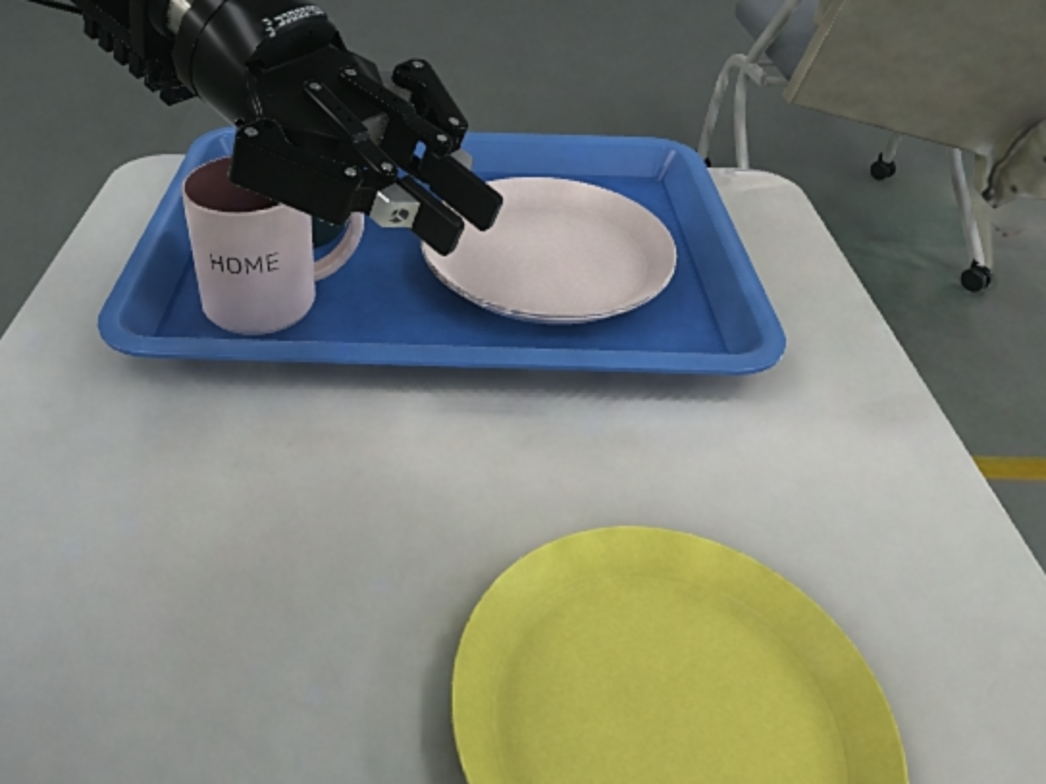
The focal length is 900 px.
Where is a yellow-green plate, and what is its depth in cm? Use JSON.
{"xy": [686, 748], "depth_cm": 37.4}
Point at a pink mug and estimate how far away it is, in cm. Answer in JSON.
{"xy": [264, 278], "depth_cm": 56.9}
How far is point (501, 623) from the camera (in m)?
0.413
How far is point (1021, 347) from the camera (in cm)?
180.6
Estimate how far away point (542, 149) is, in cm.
78.1
